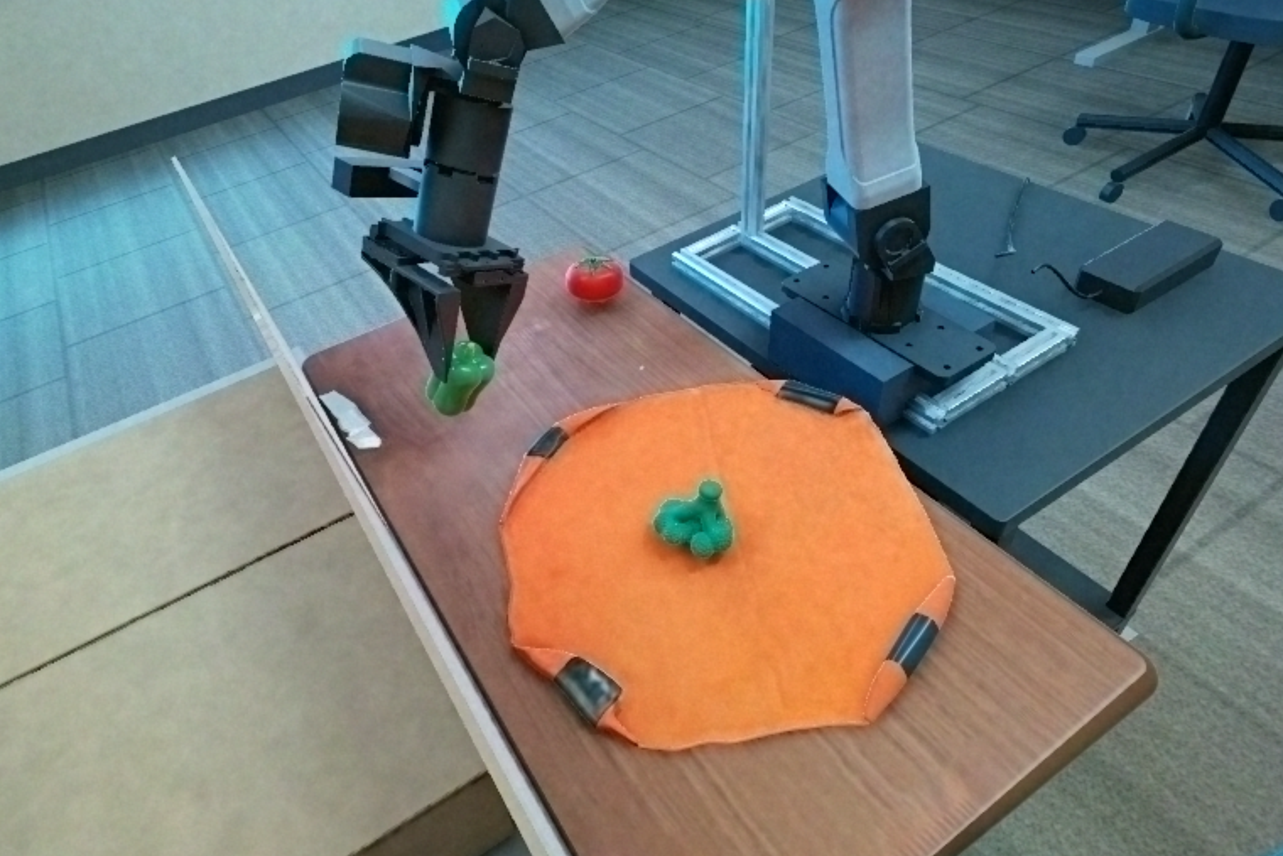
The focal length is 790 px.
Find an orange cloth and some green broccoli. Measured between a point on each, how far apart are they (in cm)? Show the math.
Orange cloth: pixel (799, 581), depth ≈ 53.7 cm
Green broccoli: pixel (698, 514), depth ≈ 55.1 cm
Gap in the image plane ≈ 7.9 cm
Depth gap = 55.1 - 53.7 = 1.4 cm
Straight-line distance = √(gap in the image plane² + depth gap²) = √(7.9² + 1.4²) = 8.0 cm
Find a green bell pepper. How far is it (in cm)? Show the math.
Location: (481, 372)
Edge pixels: (435, 410), (482, 352)
Size in the image = √((482 - 435)² + (410 - 352)²) = 75 px
Physical size ≈ 6.0 cm
Depth = focal length × physical size / size in the image = 790 × 6.0 / 75 = 63.2 cm
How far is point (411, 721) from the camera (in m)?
0.512
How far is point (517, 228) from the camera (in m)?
2.528
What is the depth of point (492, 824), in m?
0.524
